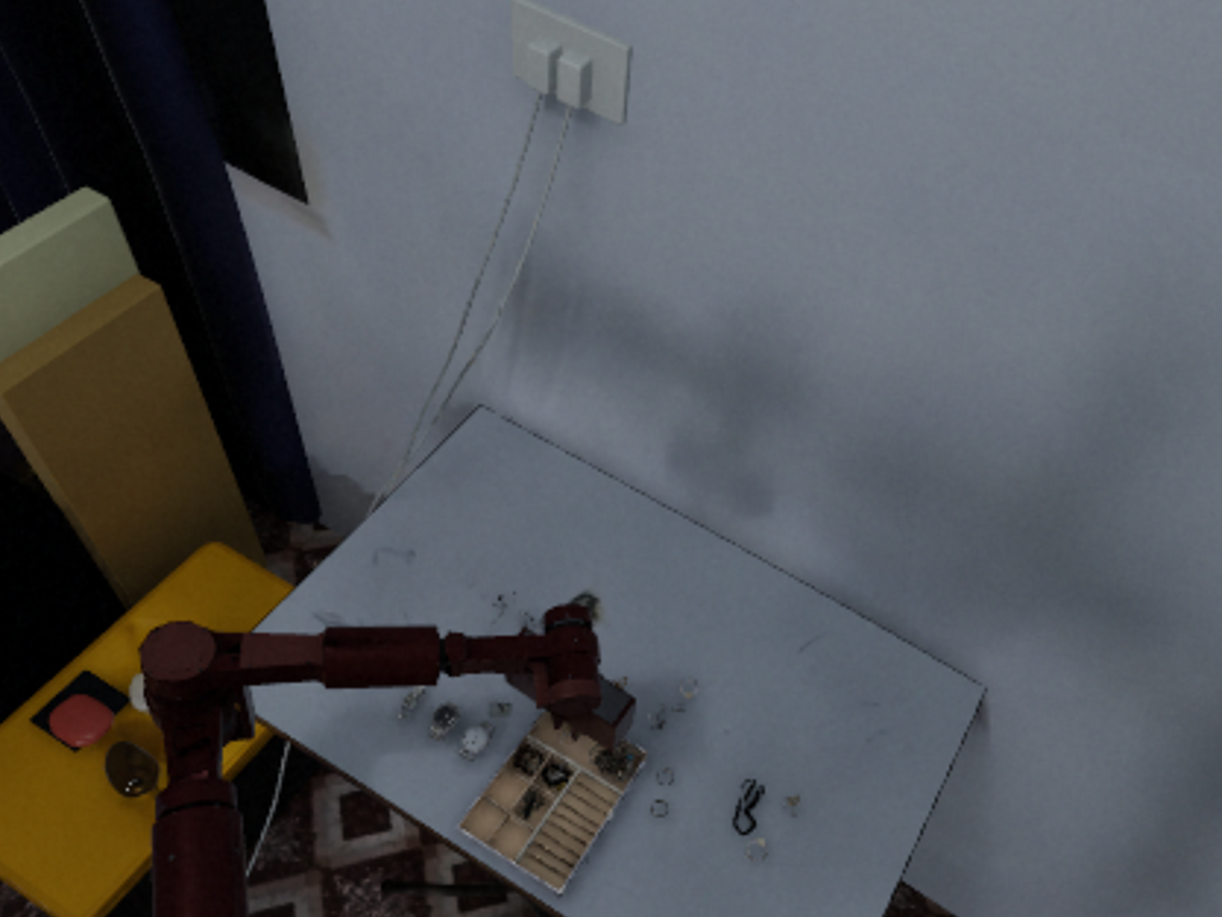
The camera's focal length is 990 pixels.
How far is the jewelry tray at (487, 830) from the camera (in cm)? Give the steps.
Actual span ≈ 16.1 cm
Edge pixels: (504, 762), (606, 827)
Span in the image = √((606 − 504)² + (827 − 762)²) = 121 px
Distance = focal length × actual span / span in the image = 990 × 16.1 / 121 = 131.7 cm
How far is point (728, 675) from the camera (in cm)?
141.6
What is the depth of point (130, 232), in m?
1.765
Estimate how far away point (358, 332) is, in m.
1.700
